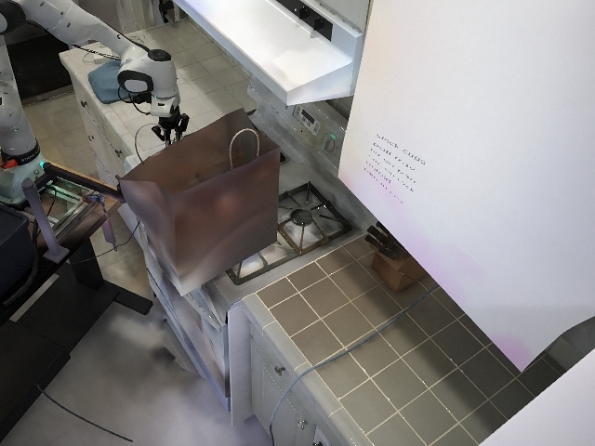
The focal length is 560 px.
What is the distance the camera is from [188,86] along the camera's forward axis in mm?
2332

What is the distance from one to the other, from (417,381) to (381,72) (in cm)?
82.7

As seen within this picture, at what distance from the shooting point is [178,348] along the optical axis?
253.9cm

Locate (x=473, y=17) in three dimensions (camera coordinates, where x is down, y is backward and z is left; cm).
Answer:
(-34.2, -92.6, -29.3)

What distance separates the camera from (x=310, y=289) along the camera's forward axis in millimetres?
1681

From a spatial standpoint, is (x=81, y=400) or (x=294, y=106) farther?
(x=81, y=400)

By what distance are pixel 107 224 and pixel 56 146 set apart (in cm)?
165.2

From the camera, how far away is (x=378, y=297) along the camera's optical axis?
167.3cm

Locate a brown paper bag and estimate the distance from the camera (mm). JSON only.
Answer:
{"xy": [207, 221], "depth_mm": 1485}

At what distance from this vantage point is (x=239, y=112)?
1.564 metres

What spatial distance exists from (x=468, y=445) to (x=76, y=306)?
183.6cm

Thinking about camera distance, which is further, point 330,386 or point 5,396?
point 5,396

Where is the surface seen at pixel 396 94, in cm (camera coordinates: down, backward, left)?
(-26.4, -114.4, -20.3)

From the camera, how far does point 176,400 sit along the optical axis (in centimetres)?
237.7

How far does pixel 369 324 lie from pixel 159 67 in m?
0.991

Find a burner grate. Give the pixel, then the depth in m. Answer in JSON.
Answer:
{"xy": [253, 275], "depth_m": 1.700}

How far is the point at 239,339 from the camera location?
1.805m

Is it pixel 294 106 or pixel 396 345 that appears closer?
pixel 396 345

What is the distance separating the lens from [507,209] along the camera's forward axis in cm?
102.0
